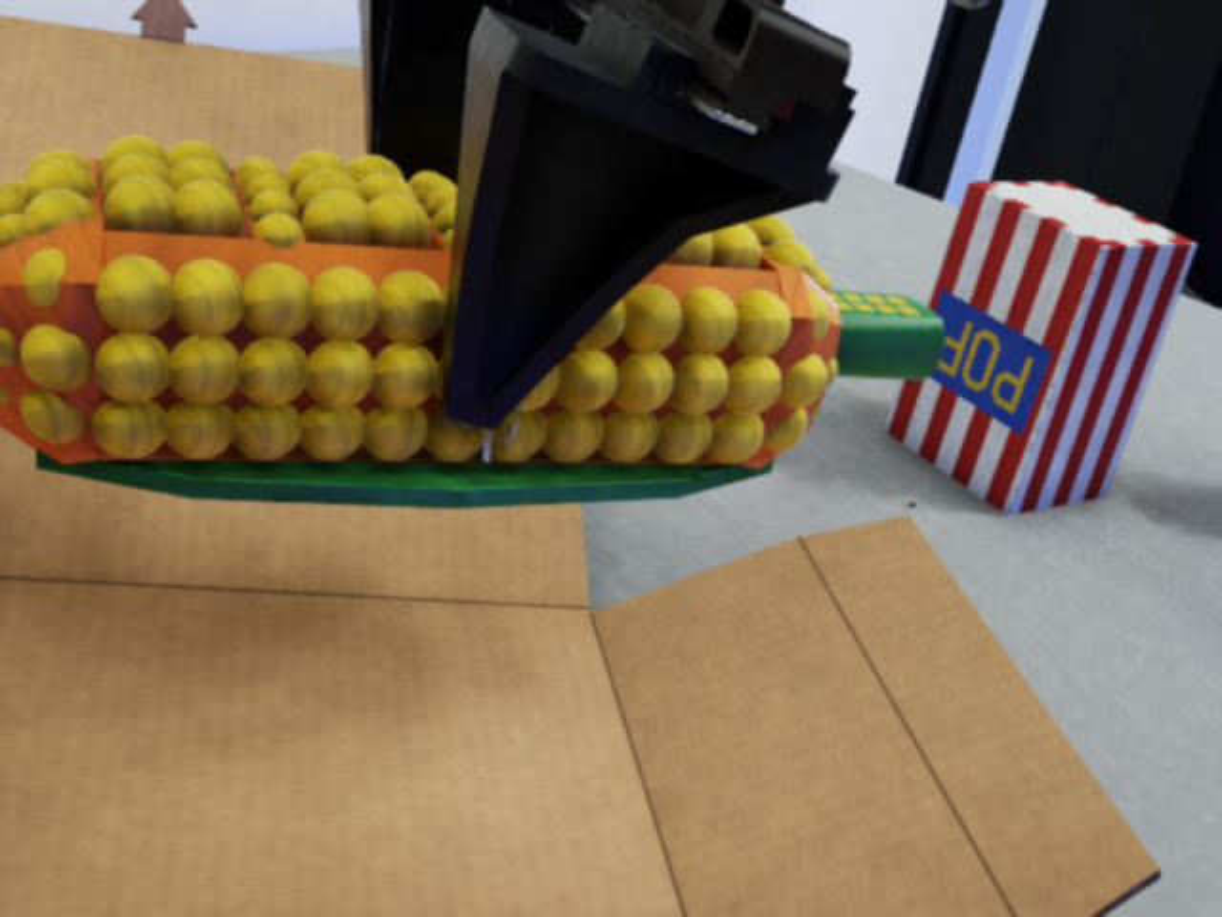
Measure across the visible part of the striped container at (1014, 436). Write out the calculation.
Real size ≈ 11.5 cm
Edges: (981, 497), (1090, 193)
Size in pixels = √((1090 − 981)² + (497 − 193)²) = 323 px
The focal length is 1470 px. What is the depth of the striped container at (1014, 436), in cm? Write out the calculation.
Distance = focal length × real size ÷ size in pixels = 1470 × 11.5 ÷ 323 = 52.3 cm
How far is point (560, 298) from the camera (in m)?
0.270
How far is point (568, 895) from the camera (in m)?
0.308
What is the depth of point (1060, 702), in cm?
41.6
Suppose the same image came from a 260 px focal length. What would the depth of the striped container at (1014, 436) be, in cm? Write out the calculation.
Distance = focal length × real size ÷ size in pixels = 260 × 11.5 ÷ 323 = 9.3 cm
